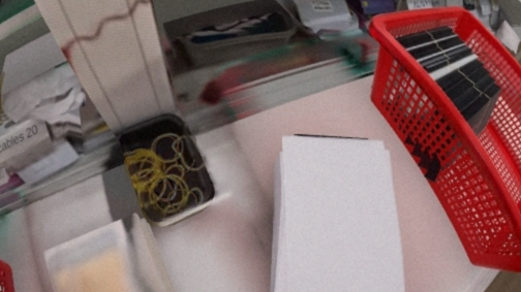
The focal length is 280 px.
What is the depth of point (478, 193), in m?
0.18
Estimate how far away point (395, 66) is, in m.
0.24
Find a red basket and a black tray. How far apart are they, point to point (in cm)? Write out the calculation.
Red basket: pixel (462, 226), depth ~ 22.5 cm
Black tray: pixel (150, 128), depth ~ 24.5 cm
Offset across the image ~ 34.8 cm
Depth offset = 24.5 - 22.5 = 2.0 cm
Distance = sqrt(offset across the image**2 + depth offset**2) = sqrt(34.8**2 + 2.0**2) = 34.9 cm
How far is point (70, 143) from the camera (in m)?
0.25
